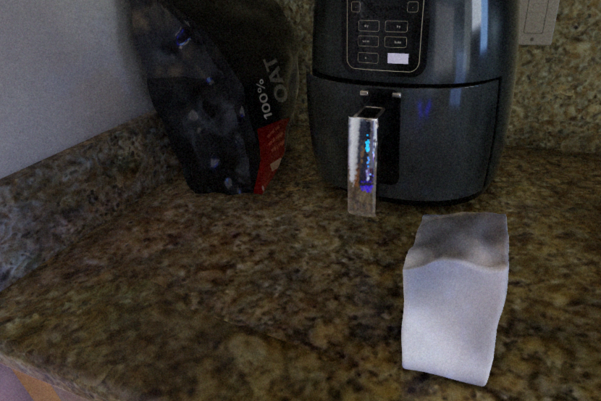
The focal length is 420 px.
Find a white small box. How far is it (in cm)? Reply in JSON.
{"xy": [457, 294], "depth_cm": 29.5}
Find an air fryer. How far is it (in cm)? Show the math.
Position in the image: (408, 159)
Opposite edges: (311, 141), (490, 151)
Apparent size = √((490 - 311)² + (151 - 141)²) = 179 px
Physical size ≈ 23.7 cm
Depth = focal length × physical size / apparent size = 420 × 23.7 / 179 = 55.6 cm
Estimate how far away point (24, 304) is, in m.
0.445
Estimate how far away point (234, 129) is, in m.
0.575
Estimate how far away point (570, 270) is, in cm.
45.0
